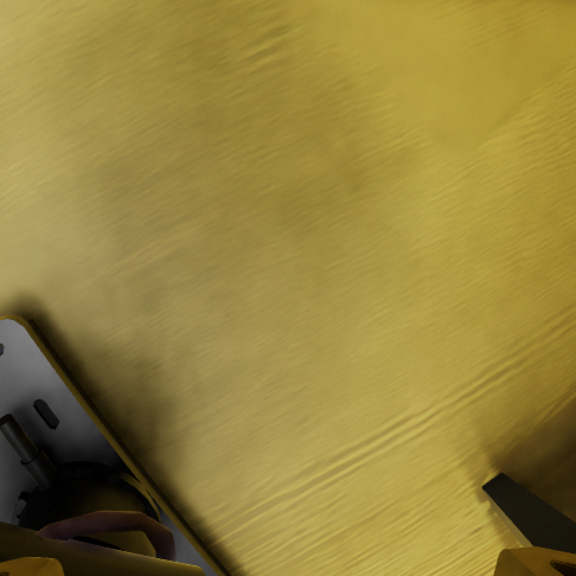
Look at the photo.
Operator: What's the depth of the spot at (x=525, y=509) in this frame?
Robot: In camera coordinates, the spot at (x=525, y=509) has a depth of 310mm.
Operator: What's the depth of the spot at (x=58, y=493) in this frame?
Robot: In camera coordinates, the spot at (x=58, y=493) has a depth of 234mm.
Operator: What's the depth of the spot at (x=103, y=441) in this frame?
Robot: In camera coordinates, the spot at (x=103, y=441) has a depth of 258mm.
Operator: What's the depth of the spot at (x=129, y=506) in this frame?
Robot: In camera coordinates, the spot at (x=129, y=506) has a depth of 243mm.
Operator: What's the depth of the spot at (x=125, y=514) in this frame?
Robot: In camera coordinates, the spot at (x=125, y=514) has a depth of 189mm.
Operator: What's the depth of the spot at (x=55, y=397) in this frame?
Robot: In camera coordinates, the spot at (x=55, y=397) has a depth of 251mm.
